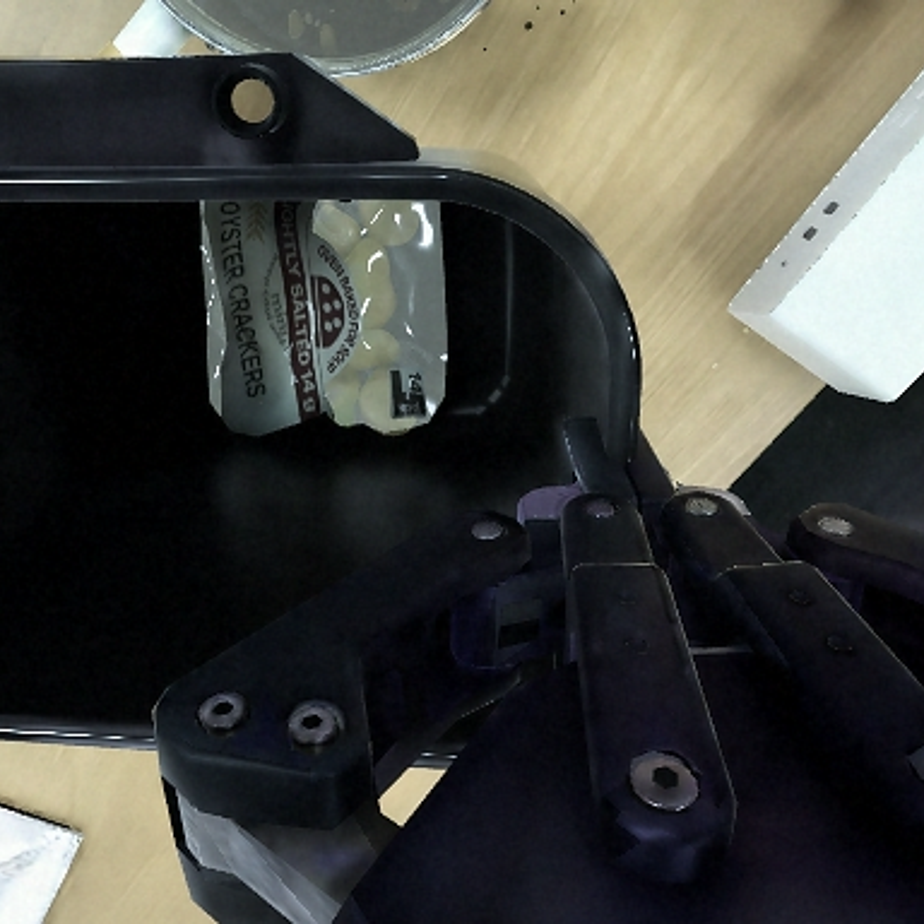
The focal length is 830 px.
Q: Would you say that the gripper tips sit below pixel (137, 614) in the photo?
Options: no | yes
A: no
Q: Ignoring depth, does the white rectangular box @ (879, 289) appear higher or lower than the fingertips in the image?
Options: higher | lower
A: higher
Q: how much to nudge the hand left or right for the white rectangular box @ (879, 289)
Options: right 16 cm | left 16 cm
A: right 16 cm
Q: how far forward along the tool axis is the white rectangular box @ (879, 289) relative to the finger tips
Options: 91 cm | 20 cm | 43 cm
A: 20 cm
